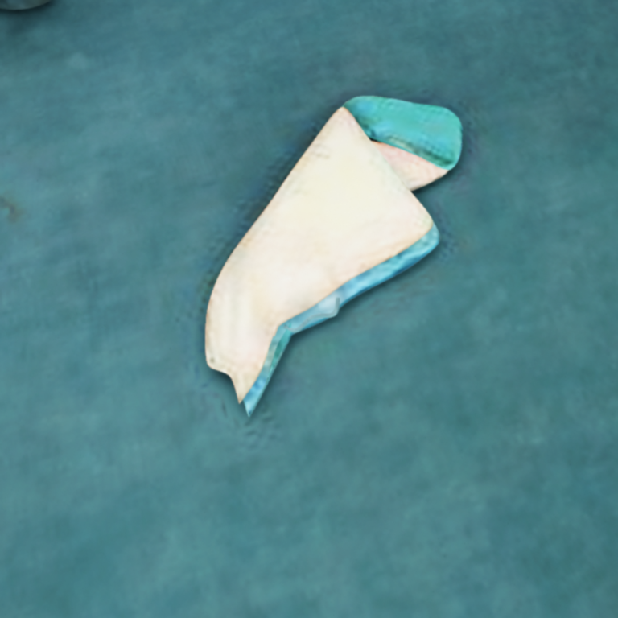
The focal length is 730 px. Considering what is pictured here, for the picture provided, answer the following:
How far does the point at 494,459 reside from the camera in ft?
1.102

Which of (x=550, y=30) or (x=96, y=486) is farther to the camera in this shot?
(x=550, y=30)

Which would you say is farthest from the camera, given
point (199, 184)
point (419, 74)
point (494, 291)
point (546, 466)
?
point (419, 74)

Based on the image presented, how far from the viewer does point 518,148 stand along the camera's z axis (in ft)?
1.329

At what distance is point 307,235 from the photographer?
1.231 feet

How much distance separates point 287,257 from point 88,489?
0.146 metres

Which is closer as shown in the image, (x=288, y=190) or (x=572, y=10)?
(x=288, y=190)

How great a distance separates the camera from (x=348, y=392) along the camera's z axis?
1.148 ft

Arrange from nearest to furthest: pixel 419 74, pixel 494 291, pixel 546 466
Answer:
1. pixel 546 466
2. pixel 494 291
3. pixel 419 74

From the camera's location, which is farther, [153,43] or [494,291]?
[153,43]

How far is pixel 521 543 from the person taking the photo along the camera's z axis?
1.052 feet

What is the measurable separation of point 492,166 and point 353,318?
0.119 metres

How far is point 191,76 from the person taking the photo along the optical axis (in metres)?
0.430

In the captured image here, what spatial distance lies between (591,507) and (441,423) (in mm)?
75

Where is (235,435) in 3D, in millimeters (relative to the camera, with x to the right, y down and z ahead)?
(-35, 59, 342)

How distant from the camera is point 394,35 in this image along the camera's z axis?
44.0 centimetres

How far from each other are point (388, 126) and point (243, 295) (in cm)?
12.9

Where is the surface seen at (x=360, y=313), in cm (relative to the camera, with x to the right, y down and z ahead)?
(2.6, 0.2, 36.7)

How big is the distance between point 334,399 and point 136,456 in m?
0.096

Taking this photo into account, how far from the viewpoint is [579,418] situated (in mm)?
343

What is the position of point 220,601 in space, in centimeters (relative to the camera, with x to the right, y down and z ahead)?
(-3.8, 12.6, 31.3)

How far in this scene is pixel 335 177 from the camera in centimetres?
39.0

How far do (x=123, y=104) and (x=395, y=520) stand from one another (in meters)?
0.276
